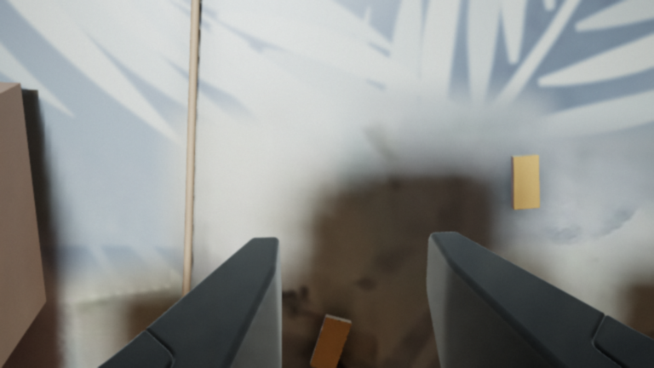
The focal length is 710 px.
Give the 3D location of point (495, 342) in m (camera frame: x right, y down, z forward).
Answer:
(0.019, 0.018, 0.079)

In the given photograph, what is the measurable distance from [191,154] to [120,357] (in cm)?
18.8

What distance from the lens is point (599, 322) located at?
73mm

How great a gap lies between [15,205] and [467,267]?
185 mm

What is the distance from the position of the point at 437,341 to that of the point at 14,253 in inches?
6.83

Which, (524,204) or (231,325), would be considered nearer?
(231,325)

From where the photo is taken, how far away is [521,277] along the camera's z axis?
0.283 ft

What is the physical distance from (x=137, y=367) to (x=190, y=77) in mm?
191

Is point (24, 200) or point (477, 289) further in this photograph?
point (24, 200)

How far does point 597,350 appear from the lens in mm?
67

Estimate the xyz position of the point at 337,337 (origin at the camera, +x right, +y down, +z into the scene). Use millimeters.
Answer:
(4, 58, 265)

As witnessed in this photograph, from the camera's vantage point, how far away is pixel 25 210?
24.0 centimetres

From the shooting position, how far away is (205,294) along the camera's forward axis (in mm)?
83

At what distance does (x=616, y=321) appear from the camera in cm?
7.3

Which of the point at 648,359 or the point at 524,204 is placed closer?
the point at 648,359

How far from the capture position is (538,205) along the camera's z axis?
25.9 centimetres

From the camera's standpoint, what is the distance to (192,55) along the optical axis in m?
0.244
